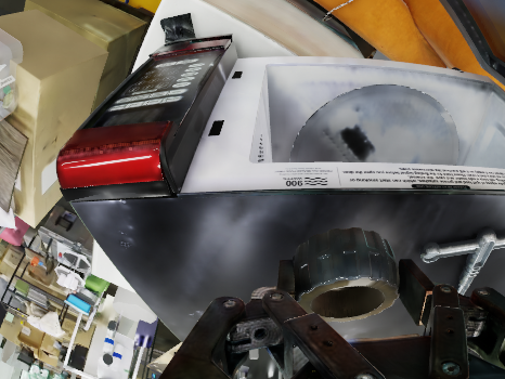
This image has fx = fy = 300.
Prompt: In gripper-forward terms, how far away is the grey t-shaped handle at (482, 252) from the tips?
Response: 2.0 in

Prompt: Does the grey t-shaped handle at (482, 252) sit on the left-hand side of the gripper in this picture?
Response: No

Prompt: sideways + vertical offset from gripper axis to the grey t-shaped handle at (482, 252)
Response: 5.3 in to the right and 0.5 in down

